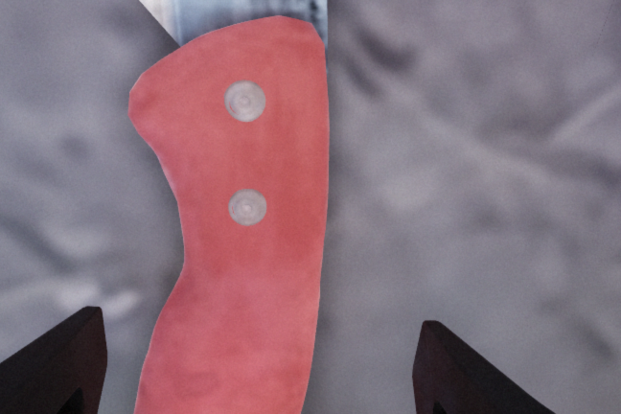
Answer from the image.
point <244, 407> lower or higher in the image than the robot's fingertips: lower
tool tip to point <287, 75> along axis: 21 millimeters
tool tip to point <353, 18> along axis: 41 millimeters
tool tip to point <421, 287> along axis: 31 millimeters
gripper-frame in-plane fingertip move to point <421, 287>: right: 38 millimeters and down: 12 millimeters
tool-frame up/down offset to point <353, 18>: up: 50 millimeters
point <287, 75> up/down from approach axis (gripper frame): up: 44 millimeters
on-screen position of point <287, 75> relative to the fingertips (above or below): above
